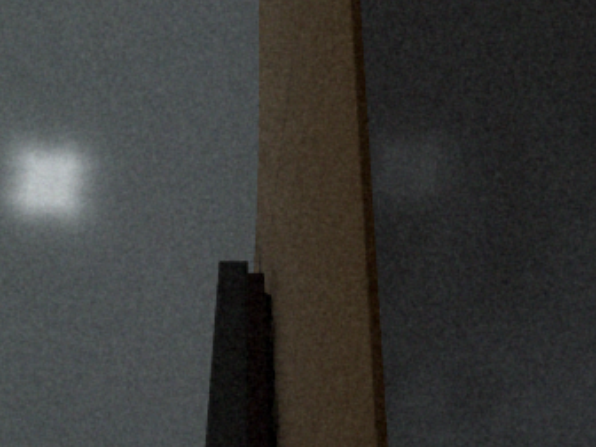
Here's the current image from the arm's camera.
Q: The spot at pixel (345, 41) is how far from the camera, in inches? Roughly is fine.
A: 2
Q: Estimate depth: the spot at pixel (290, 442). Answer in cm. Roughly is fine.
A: 9
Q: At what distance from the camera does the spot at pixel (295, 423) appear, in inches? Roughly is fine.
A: 3
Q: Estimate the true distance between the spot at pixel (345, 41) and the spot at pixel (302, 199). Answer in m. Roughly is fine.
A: 0.03
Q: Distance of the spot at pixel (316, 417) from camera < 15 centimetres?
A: yep
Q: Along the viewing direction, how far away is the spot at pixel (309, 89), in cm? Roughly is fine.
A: 7
